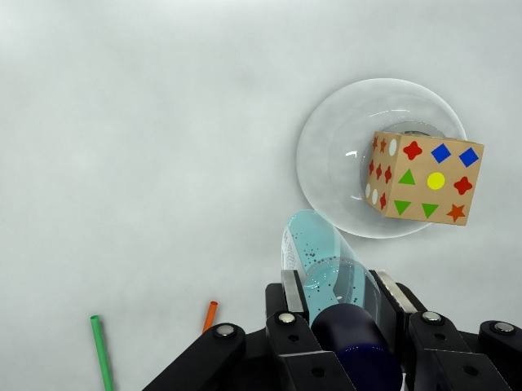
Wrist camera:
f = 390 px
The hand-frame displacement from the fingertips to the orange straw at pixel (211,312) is 7.6 centimetres to the left, 12.8 centimetres down and 21.9 centimetres forward.
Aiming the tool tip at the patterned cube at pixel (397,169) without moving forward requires 5.9 centimetres to the right and 3.9 centimetres up.
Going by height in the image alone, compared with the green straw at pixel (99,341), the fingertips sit higher.
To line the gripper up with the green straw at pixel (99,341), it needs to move 19.4 centimetres to the left.
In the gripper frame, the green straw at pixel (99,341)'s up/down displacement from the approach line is 16.1 centimetres down.
